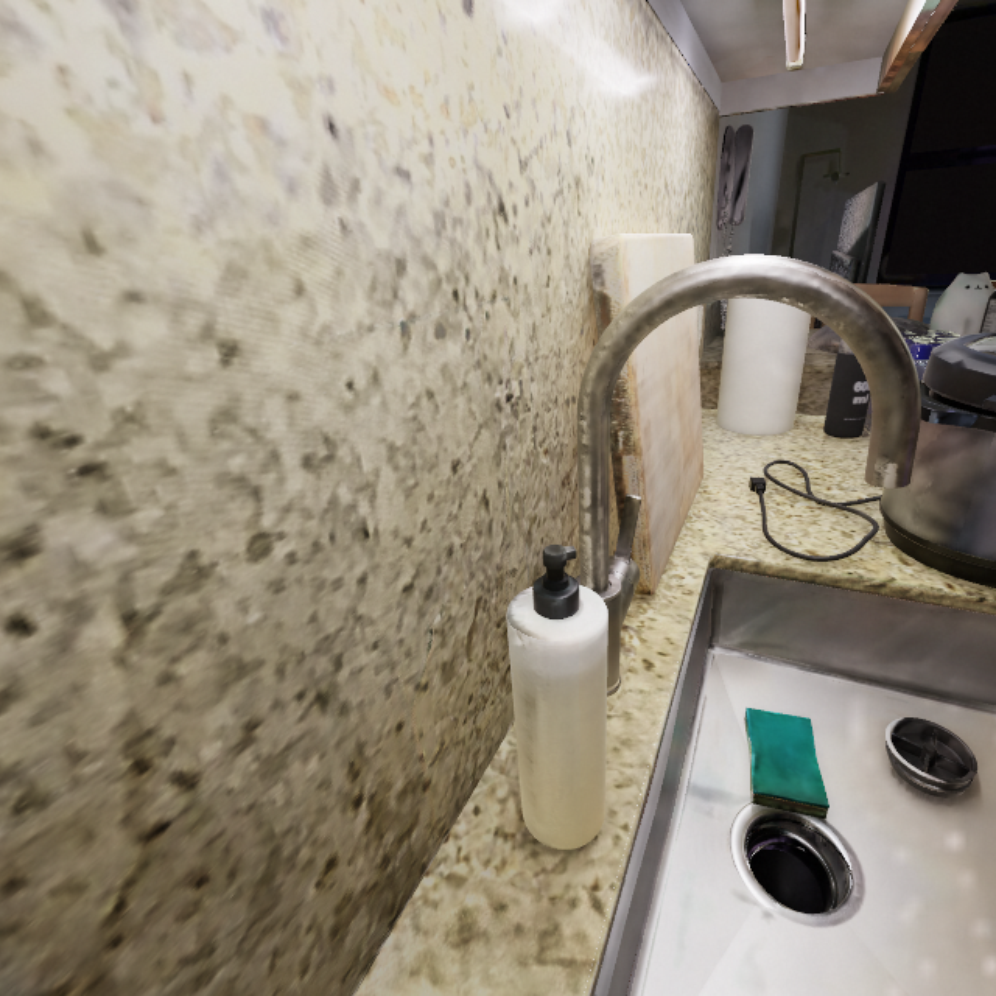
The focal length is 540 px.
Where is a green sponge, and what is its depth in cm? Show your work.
Position in the image: (775, 757)
Opposite edges: (782, 712), (790, 812)
Size in pixels = sqrt((790 - 782)^2 + (812 - 712)^2) = 100 px
Actual size: about 11.1 cm
Distance = focal length * actual size / size in pixels = 540 * 11.1 / 100 = 59.9 cm
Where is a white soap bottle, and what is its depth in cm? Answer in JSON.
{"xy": [571, 673], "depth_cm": 29.8}
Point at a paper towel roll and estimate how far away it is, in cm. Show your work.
Position in the image: (763, 364)
Opposite edges: (722, 363), (802, 371)
Size in pixels = sqrt((802 - 722)^2 + (371 - 363)^2) = 80 px
Actual size: about 15.0 cm
Distance = focal length * actual size / size in pixels = 540 * 15.0 / 80 = 101.2 cm
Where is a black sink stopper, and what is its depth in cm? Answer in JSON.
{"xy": [954, 761], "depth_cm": 55.4}
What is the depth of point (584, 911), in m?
0.330
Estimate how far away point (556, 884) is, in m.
0.344
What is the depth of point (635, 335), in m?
0.354
